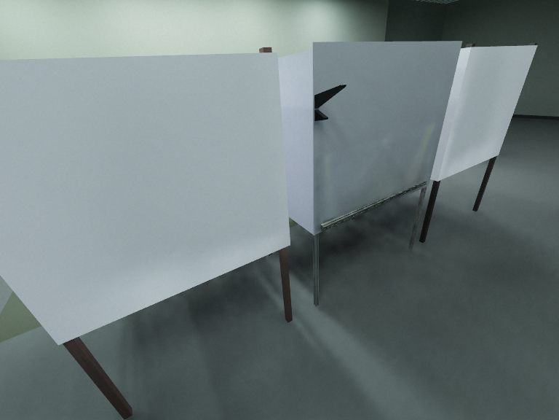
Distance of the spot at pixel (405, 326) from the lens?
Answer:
Roughly 1.69 meters.
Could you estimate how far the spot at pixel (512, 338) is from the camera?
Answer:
Roughly 1.56 meters.
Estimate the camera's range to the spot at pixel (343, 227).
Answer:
Roughly 2.84 meters.
